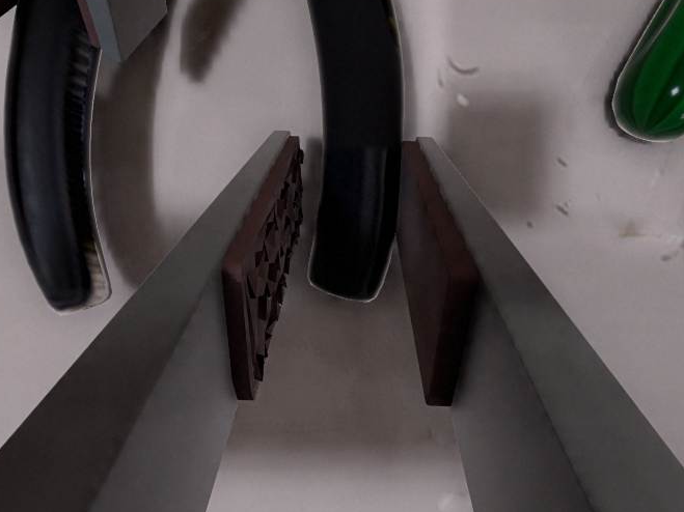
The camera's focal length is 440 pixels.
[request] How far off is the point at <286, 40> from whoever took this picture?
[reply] 4.4 inches
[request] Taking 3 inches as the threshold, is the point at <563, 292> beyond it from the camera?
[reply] Yep
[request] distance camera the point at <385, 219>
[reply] 3.5 inches
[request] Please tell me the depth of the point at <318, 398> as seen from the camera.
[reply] 4.7 inches
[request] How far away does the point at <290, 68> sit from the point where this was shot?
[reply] 4.4 inches
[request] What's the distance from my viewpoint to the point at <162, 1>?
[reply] 3.7 inches
